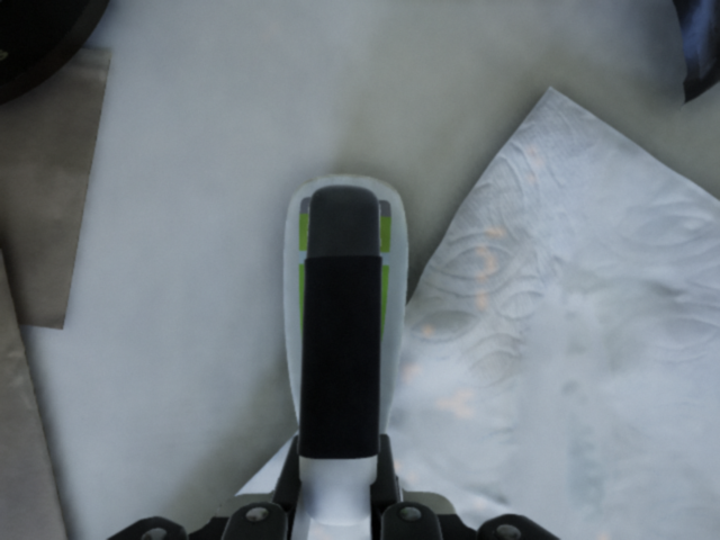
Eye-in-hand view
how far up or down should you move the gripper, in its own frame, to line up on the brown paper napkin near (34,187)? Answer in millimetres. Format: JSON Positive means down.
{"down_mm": -88}
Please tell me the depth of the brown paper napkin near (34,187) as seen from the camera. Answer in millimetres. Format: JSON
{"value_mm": 176}
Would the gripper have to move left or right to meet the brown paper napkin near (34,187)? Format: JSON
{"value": "left"}
